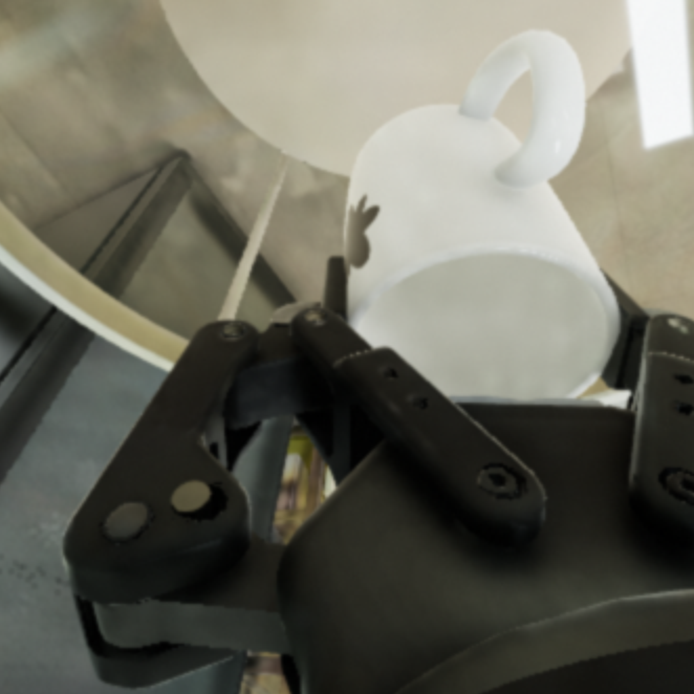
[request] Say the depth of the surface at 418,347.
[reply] 181 millimeters
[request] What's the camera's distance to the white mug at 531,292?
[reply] 176 millimeters
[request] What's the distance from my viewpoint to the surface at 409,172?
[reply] 139 millimeters
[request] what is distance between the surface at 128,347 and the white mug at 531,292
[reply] 312 millimeters
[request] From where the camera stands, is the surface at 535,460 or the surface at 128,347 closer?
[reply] The surface at 535,460
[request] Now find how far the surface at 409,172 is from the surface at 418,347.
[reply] 63 millimeters
